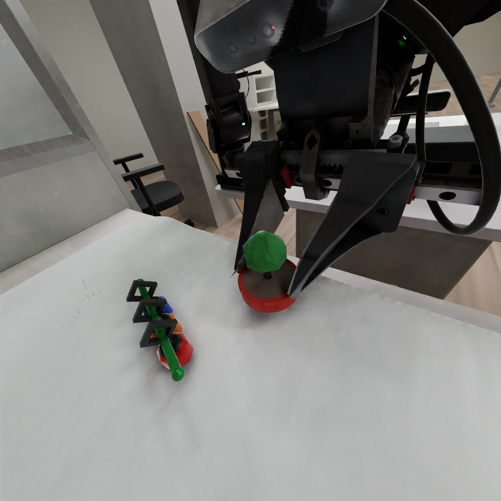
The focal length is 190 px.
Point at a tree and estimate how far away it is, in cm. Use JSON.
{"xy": [268, 263], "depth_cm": 9.3}
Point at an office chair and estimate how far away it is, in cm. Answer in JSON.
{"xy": [151, 194], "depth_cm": 133.7}
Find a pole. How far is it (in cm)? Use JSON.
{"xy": [167, 351], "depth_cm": 8.8}
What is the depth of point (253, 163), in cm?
12.4
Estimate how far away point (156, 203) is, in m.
1.196
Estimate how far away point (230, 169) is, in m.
0.173
